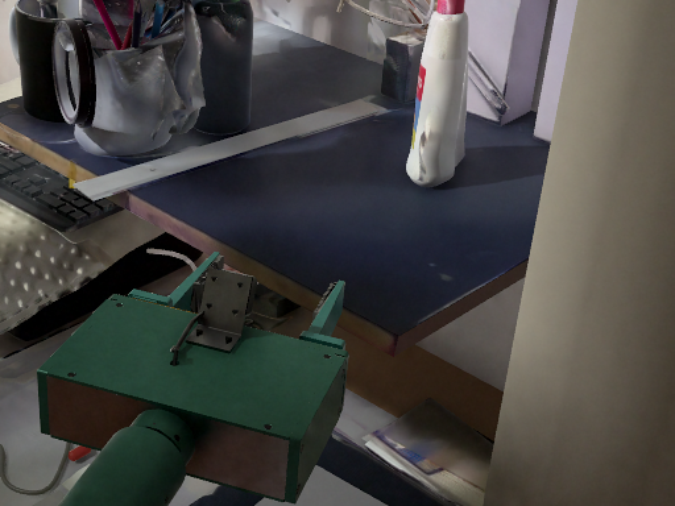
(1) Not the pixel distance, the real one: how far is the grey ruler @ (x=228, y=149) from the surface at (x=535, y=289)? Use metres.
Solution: About 0.603 metres.
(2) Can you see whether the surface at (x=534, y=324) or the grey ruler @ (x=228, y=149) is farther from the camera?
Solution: The grey ruler @ (x=228, y=149).
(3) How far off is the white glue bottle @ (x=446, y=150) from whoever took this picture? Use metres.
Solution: About 0.970 metres.
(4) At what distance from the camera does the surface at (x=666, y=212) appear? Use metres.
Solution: About 0.405 metres.
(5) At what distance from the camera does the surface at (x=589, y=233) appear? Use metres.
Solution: About 0.422 metres.
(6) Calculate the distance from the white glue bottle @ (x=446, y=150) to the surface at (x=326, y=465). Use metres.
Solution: About 0.384 metres.
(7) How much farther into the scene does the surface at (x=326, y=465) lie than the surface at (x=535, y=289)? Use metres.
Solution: About 0.710 metres.
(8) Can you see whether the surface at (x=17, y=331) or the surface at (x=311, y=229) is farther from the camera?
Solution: The surface at (x=17, y=331).
